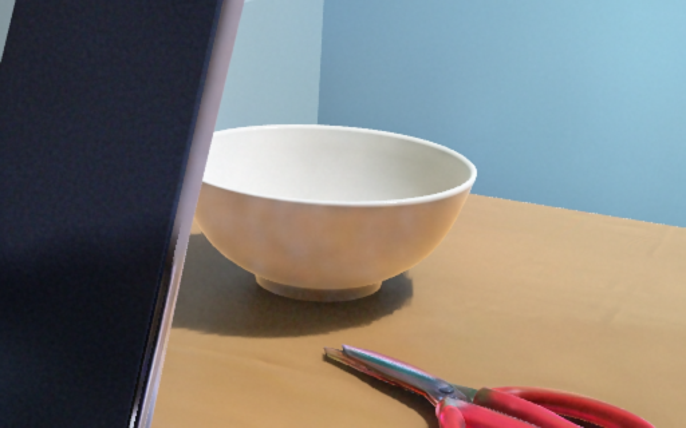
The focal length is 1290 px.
The estimated depth of the red scissors at [466, 405] from the camera is 48.2 cm.
The estimated depth of the point at [374, 244] from the camera is 56.6 cm.
The estimated depth of the china rice bowl at [304, 232] from the camera is 55.8 cm.
The estimated depth of the point at [683, 329] from the camera is 59.9 cm.
The estimated depth of the point at [343, 355] from the camera is 53.9 cm.
The estimated depth of the point at [539, 253] from the camera is 69.5 cm.
